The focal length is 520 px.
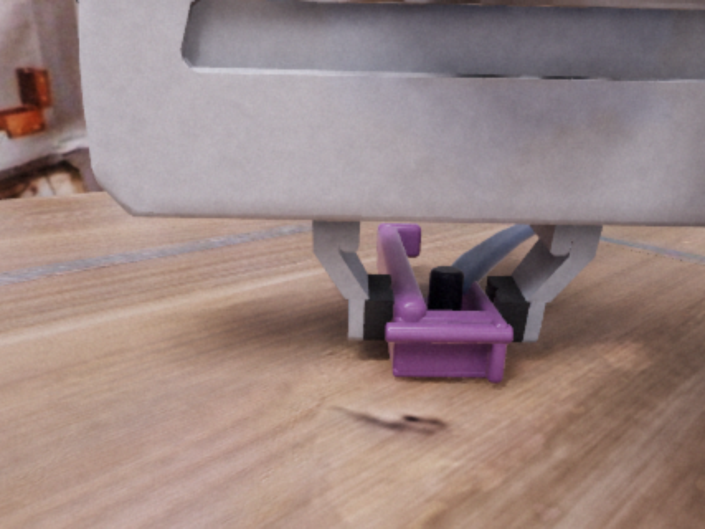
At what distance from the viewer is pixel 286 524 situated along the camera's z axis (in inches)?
4.21

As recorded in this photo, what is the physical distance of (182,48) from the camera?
12.2 cm

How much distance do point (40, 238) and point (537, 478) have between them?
12.72 inches

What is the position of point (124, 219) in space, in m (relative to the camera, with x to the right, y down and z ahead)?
(-0.171, -0.034, 0.387)

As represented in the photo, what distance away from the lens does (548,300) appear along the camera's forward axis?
163mm

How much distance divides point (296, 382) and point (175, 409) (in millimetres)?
36

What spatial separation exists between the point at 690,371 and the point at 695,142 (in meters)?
0.08

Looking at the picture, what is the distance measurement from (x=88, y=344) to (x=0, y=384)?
0.03 m

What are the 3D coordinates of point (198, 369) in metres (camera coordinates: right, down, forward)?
(-0.050, 0.034, 0.169)

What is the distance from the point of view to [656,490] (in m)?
0.12

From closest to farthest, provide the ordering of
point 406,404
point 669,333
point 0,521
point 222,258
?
1. point 0,521
2. point 406,404
3. point 669,333
4. point 222,258

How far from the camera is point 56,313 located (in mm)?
212

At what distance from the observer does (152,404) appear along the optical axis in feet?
0.49

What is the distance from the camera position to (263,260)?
29.0cm

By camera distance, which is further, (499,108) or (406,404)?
(406,404)

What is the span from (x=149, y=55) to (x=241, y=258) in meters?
0.18

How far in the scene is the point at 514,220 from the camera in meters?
0.14

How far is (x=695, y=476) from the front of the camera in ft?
0.41

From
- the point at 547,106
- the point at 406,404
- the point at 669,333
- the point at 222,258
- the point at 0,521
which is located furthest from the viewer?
the point at 222,258

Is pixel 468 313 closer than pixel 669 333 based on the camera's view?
Yes

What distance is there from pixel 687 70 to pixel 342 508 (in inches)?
5.17

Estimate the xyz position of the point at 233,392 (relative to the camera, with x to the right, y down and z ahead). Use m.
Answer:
(-0.036, 0.039, 0.156)

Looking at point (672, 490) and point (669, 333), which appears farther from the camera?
point (669, 333)
